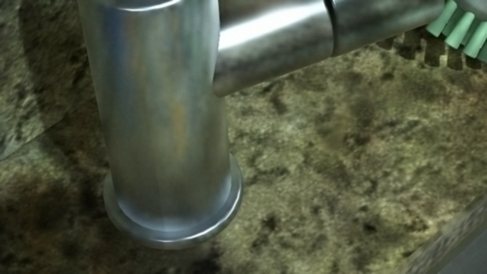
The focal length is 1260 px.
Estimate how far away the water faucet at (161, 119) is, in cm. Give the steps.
Physical span ≈ 3.8 cm
Edge pixels: (102, 128), (226, 111)
Span in the image = sqrt((226 - 102)^2 + (128 - 111)^2) = 125 px
Distance from the camera = focal length * physical span / span in the image = 1260 * 3.8 / 125 = 38.3 cm
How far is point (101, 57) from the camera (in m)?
0.347
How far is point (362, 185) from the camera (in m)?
0.421
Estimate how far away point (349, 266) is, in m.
0.401
